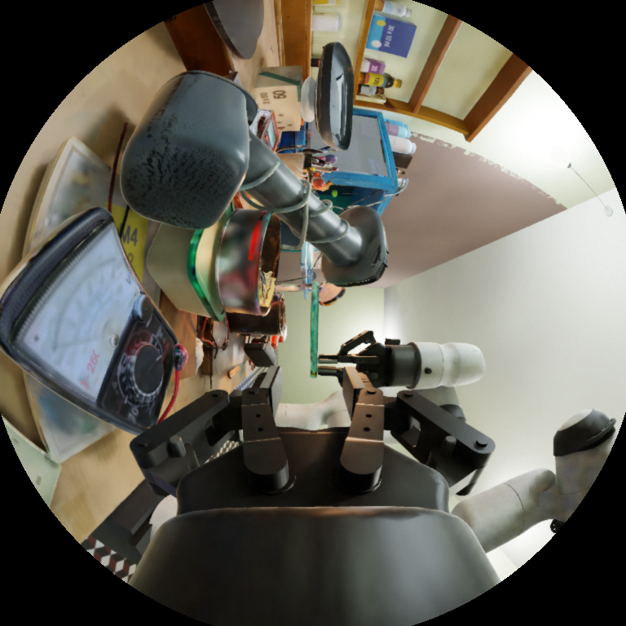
The analog multimeter near <81, 289> nearer to the lens than the tan cardboard box near <273, 91>?
yes
The surface at <246, 539> nearer to the lens than the surface at <127, 405>?
yes
The surface at <440, 531> nearer to the lens than the surface at <176, 277>?
yes
The surface at <231, 328> nearer to the lens than the surface at <380, 407>?
no
The surface at <356, 265> — depth? (in centimeters)
37
Give an estimate of the distance between the analog multimeter near <81, 289> and the tan cardboard box near <273, 91>. (in centimeters)
52
